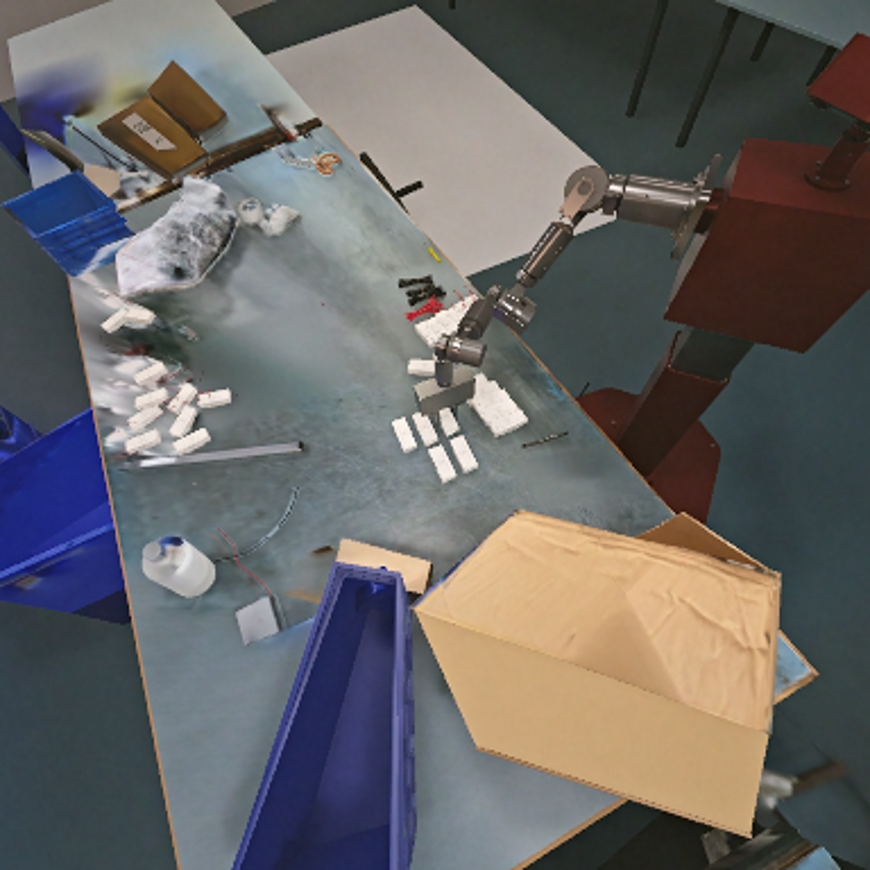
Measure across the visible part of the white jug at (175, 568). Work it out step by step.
Actual size ≈ 10.3 cm
Edge pixels: (167, 586), (188, 544)
Apparent size = sqrt((188 - 167)^2 + (586 - 544)^2) = 47 px
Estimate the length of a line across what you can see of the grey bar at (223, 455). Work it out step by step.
Actual size ≈ 49.7 cm
Edge pixels: (134, 466), (303, 447)
Apparent size = sqrt((303 - 134)^2 + (466 - 447)^2) = 170 px
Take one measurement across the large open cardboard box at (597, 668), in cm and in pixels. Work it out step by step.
Actual size ≈ 37.4 cm
Edge pixels: (563, 776), (641, 532)
Apparent size = sqrt((641 - 563)^2 + (776 - 532)^2) = 256 px
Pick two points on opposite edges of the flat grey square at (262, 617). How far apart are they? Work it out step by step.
Actual size ≈ 9.9 cm
Edge pixels: (240, 627), (280, 611)
Apparent size = sqrt((280 - 240)^2 + (627 - 611)^2) = 43 px
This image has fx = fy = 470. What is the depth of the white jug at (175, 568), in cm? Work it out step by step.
Distance = focal length * actual size / apparent size = 470 * 10.3 / 47 = 103.0 cm
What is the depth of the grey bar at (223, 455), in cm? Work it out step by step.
Distance = focal length * actual size / apparent size = 470 * 49.7 / 170 = 137.4 cm
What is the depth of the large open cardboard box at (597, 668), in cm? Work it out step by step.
Distance = focal length * actual size / apparent size = 470 * 37.4 / 256 = 68.7 cm
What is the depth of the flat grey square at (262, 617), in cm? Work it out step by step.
Distance = focal length * actual size / apparent size = 470 * 9.9 / 43 = 108.2 cm
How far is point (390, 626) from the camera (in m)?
1.055
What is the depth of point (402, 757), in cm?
67.1
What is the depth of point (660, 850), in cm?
108.6
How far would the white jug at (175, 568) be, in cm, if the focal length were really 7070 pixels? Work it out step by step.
Distance = focal length * actual size / apparent size = 7070 * 10.3 / 47 = 1549.4 cm
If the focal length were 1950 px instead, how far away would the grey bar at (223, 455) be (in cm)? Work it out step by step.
Distance = focal length * actual size / apparent size = 1950 * 49.7 / 170 = 570.1 cm
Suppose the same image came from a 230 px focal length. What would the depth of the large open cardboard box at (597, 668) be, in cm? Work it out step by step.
Distance = focal length * actual size / apparent size = 230 * 37.4 / 256 = 33.6 cm
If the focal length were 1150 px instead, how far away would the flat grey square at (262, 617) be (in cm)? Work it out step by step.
Distance = focal length * actual size / apparent size = 1150 * 9.9 / 43 = 264.8 cm
